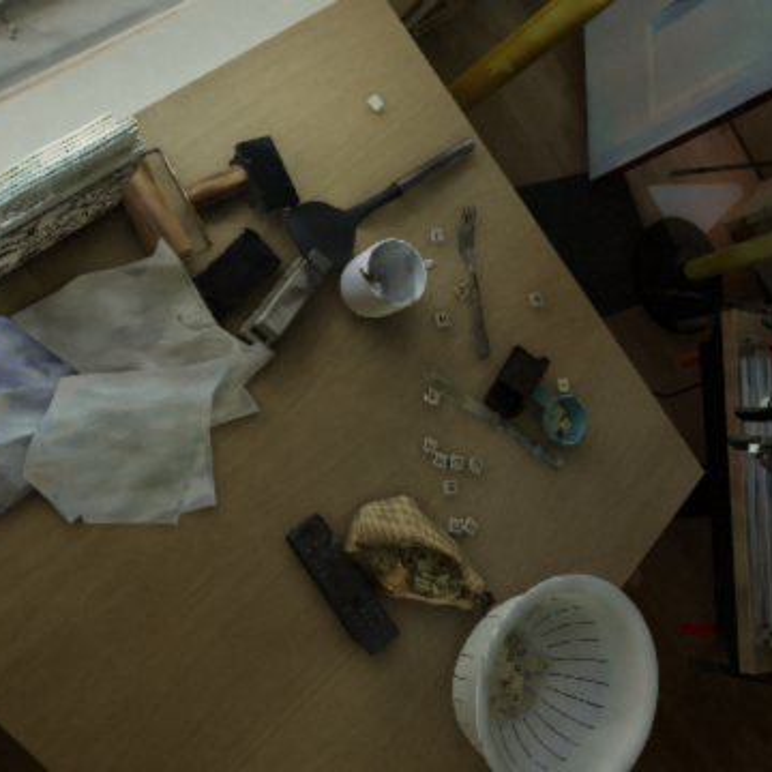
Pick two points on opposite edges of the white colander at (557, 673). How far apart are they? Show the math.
Physical size ≈ 25.9 cm
Endpoints: (454, 673), (658, 673)
Apparent size = 658 - 454 = 204 px
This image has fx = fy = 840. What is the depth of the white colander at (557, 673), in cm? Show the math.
Distance = focal length × physical size / apparent size = 840 × 25.9 / 204 = 106.6 cm
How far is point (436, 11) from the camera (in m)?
2.111
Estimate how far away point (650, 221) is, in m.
2.484
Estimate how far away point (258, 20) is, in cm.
108.8
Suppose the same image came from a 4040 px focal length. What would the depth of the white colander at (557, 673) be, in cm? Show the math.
Distance = focal length × physical size / apparent size = 4040 × 25.9 / 204 = 512.9 cm
